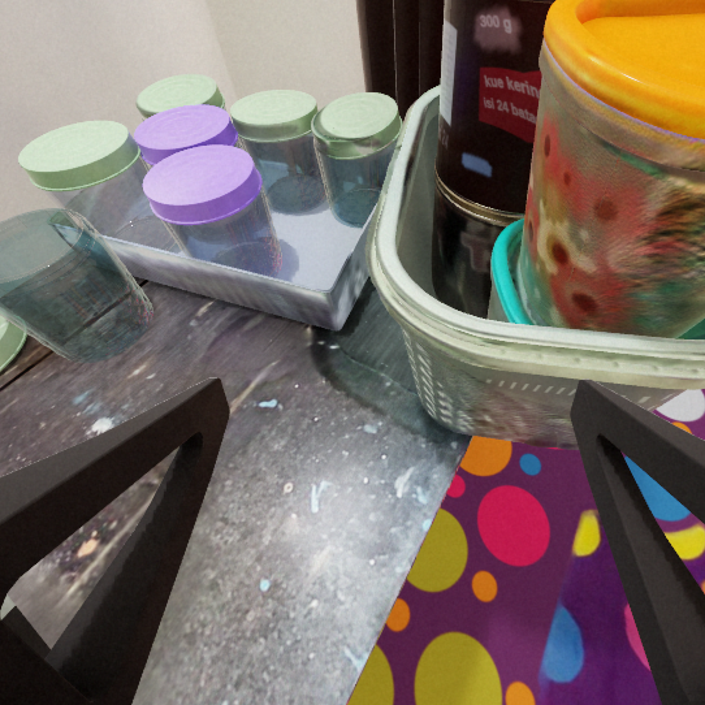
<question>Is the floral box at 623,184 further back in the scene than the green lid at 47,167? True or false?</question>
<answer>False.</answer>
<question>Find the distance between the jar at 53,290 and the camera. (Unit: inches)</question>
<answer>Estimated at 12.6 in.</answer>
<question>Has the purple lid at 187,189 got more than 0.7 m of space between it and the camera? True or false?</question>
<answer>False.</answer>
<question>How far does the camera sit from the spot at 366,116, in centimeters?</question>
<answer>Looks like 36.6 cm.</answer>
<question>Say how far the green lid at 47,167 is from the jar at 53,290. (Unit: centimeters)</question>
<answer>approx 12.8 cm</answer>
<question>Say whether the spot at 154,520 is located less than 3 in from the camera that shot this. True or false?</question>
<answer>False.</answer>
